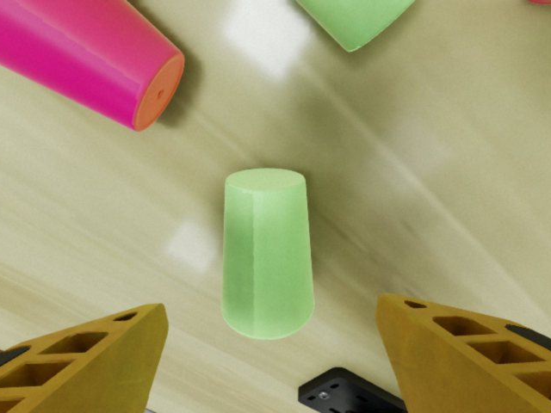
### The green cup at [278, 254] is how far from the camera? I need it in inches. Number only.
4.7

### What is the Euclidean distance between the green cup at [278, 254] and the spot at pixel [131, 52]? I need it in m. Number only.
0.102

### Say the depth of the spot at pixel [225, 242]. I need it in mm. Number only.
131

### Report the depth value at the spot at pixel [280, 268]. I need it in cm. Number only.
12.2

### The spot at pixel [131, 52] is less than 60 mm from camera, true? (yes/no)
no

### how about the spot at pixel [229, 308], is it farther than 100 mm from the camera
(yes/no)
yes

